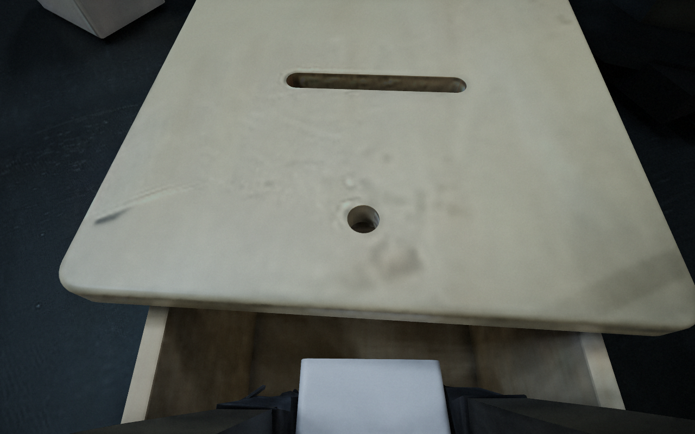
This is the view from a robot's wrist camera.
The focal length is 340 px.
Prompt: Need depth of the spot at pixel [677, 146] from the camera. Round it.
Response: 0.24 meters

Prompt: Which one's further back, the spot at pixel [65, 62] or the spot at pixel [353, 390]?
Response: The spot at pixel [65, 62]

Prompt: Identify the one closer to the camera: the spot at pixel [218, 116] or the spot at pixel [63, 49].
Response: The spot at pixel [218, 116]

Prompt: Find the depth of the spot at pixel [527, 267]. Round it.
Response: 0.08 meters

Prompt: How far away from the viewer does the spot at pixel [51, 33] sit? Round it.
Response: 0.32 meters

